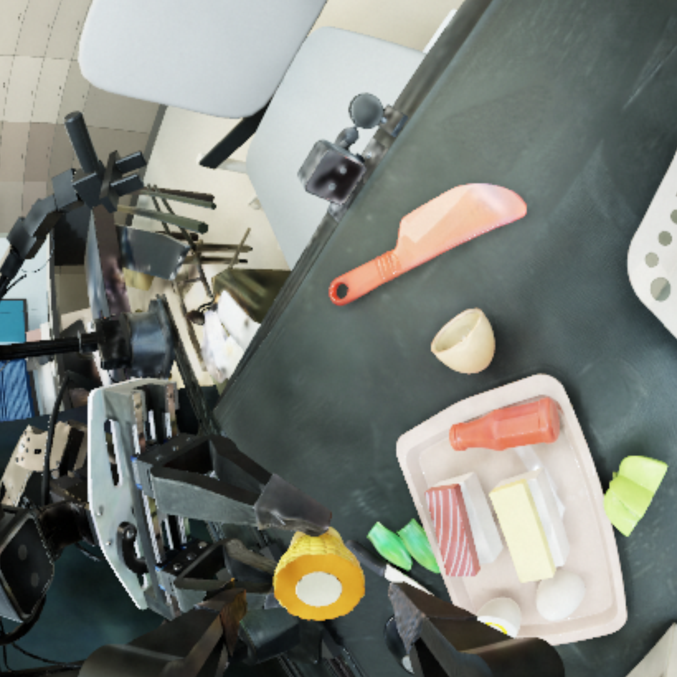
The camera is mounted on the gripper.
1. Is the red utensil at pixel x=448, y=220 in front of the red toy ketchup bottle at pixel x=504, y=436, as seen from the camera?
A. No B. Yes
A. No
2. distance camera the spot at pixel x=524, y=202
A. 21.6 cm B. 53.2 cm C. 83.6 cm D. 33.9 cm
A. 21.6 cm
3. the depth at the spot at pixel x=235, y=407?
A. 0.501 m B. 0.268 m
A. 0.501 m
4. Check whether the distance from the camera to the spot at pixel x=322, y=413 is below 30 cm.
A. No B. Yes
A. No
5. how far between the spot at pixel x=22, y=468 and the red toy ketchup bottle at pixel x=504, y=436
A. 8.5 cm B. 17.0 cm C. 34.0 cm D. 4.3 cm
C. 34.0 cm
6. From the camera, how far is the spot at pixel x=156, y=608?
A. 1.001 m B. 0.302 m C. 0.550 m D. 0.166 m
D. 0.166 m
